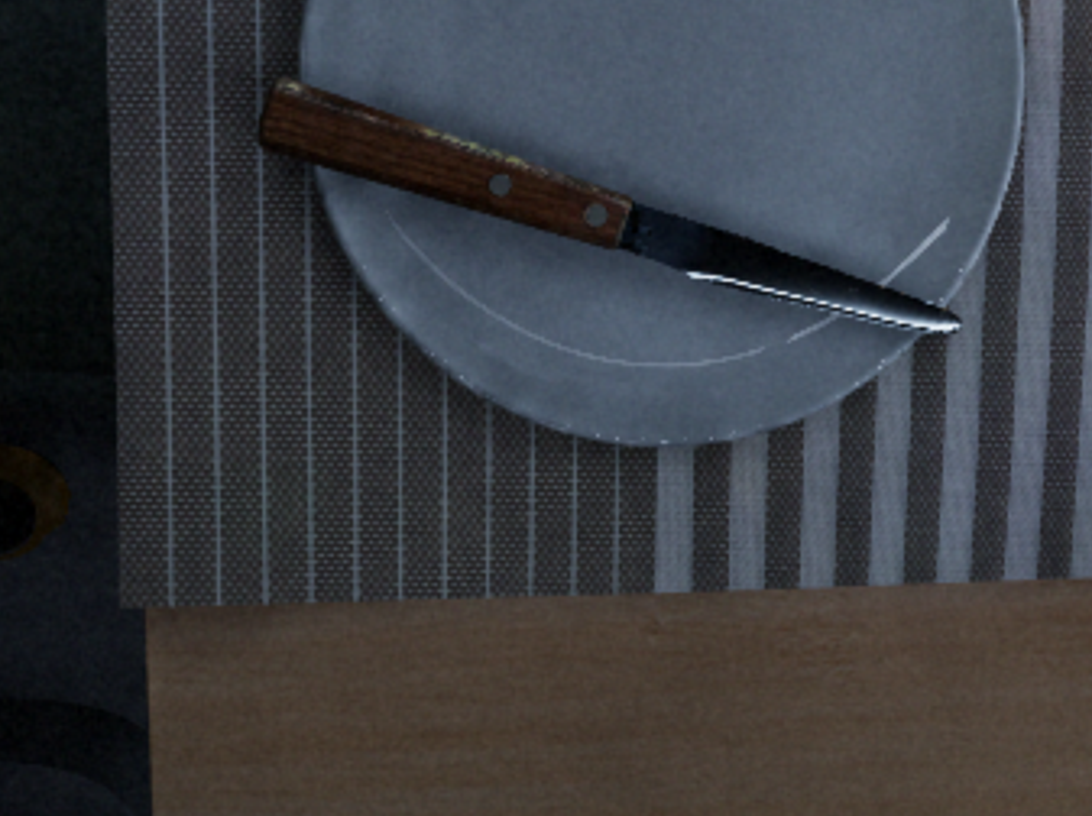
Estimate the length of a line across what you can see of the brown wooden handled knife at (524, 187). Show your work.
Physical span ≈ 19.9 cm
Endpoints: (263, 110), (958, 315)
Span in the image = √((958 − 263)² + (315 − 110)²) = 725 px
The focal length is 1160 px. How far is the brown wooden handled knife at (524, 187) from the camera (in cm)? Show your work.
Distance from the camera = focal length × physical span ÷ span in the image = 1160 × 19.9 ÷ 725 = 31.8 cm
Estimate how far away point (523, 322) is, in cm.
32.6
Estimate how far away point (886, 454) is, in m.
0.35
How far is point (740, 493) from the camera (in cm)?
34.8
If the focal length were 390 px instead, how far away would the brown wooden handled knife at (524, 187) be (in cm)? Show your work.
Distance from the camera = focal length × physical span ÷ span in the image = 390 × 19.9 ÷ 725 = 10.7 cm
